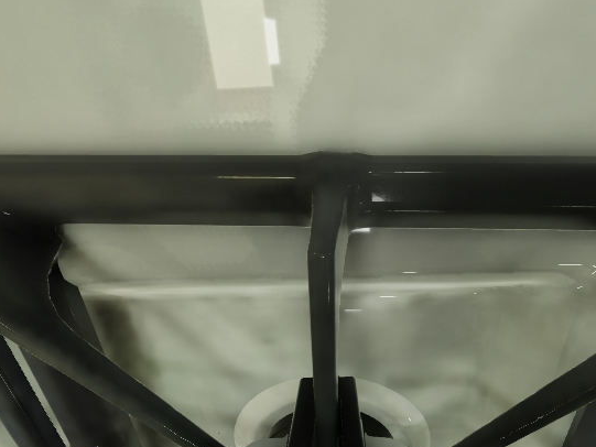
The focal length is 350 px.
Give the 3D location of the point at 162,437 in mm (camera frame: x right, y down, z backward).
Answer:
(-76, 122, -207)

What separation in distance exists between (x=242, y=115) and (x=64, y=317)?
98 millimetres

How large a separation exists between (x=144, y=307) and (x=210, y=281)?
0.060 m

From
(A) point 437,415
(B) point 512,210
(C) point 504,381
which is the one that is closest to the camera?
(B) point 512,210

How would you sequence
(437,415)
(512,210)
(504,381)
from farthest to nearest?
(437,415)
(504,381)
(512,210)

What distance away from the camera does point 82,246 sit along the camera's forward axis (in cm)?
12.2

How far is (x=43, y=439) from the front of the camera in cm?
16.1

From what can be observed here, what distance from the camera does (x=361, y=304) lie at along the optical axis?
0.149 m

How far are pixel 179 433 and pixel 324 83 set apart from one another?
11.0 cm

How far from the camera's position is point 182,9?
87mm

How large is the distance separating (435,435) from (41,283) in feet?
0.598

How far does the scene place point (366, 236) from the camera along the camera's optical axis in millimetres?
107

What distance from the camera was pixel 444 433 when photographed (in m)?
0.172

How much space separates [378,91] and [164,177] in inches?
2.37

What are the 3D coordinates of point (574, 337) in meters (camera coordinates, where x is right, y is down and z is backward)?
(0.099, 0.041, -0.116)

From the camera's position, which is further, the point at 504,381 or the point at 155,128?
the point at 504,381

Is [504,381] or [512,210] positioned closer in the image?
[512,210]

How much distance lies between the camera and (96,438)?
0.514ft

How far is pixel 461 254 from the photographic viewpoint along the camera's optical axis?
0.105 m

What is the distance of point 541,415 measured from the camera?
8.7 cm

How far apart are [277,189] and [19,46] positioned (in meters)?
0.074

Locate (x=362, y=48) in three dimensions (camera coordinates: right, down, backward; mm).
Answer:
(16, -43, -85)

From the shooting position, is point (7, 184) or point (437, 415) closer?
point (7, 184)
